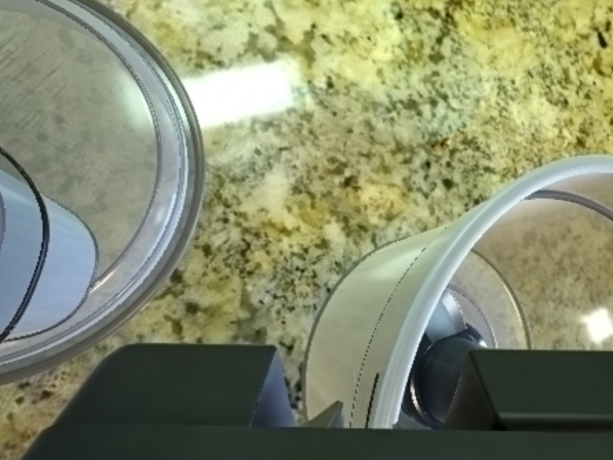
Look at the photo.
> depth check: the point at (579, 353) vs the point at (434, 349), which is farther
The point at (434, 349)
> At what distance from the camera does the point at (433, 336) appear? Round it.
0.23 meters
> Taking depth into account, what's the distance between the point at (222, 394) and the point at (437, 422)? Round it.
0.22 meters
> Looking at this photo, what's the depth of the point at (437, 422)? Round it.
0.23 meters
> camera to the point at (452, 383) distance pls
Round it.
0.20 meters
